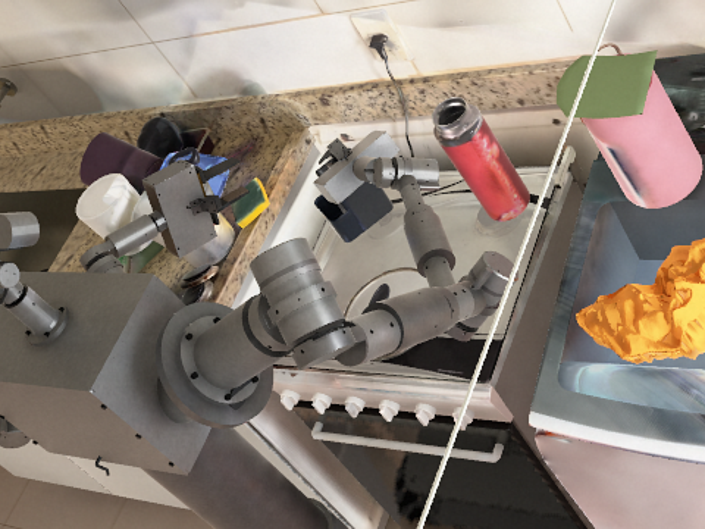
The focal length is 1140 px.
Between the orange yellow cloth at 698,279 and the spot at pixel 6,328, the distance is 3ft.
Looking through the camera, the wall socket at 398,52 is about 7ft away.
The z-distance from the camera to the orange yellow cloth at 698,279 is 5ft.
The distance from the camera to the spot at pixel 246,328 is 4ft.
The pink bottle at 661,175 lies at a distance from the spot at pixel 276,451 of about 4ft.
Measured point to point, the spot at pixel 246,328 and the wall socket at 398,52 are 3ft apart.
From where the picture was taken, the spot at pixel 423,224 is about 6ft away.
